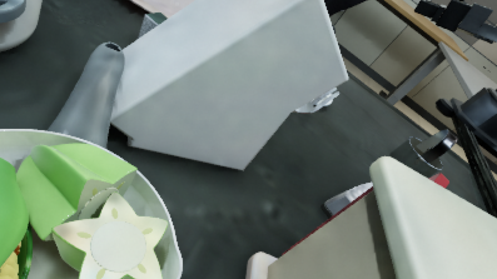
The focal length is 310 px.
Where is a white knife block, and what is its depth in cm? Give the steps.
Pixel: (177, 76)
Endpoints: (129, 146), (327, 11)
Size in pixels = √((327 - 129)² + (146 - 11)²) = 240 px
Actual size ≈ 14.2 cm
Distance = focal length × actual size / size in pixels = 310 × 14.2 / 240 = 18.3 cm
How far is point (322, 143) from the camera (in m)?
0.351
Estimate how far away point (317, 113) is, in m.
0.393
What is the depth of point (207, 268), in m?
0.186
